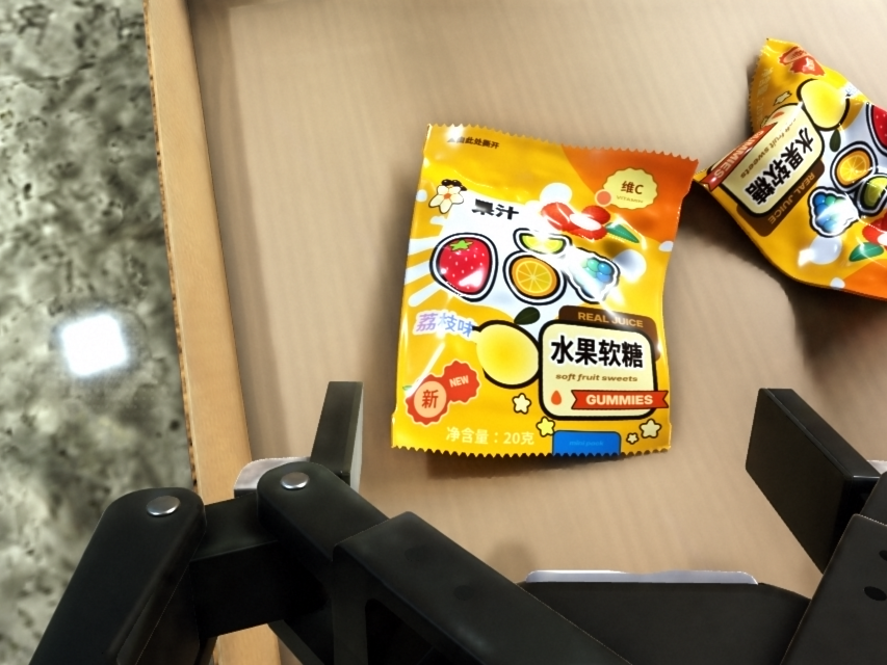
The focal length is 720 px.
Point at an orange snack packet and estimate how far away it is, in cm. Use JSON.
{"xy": [486, 276], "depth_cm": 21.9}
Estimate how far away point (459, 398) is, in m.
0.21
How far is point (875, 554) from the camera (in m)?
0.09
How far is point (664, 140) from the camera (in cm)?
26.5
